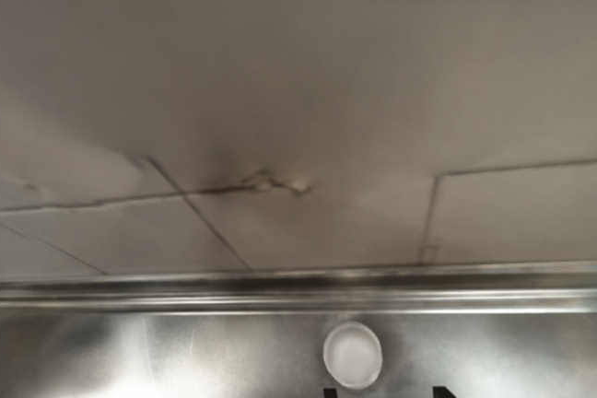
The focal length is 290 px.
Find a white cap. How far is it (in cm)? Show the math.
Location: (361, 360)
Endpoints: (323, 355), (381, 355)
Span in pixels = 381 − 323 = 58 px
True span ≈ 5.5 cm
Depth = focal length × true span / span in pixels = 290 × 5.5 / 58 = 27.5 cm
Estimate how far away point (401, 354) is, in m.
0.291
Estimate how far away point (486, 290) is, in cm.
30.3
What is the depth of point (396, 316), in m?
0.313
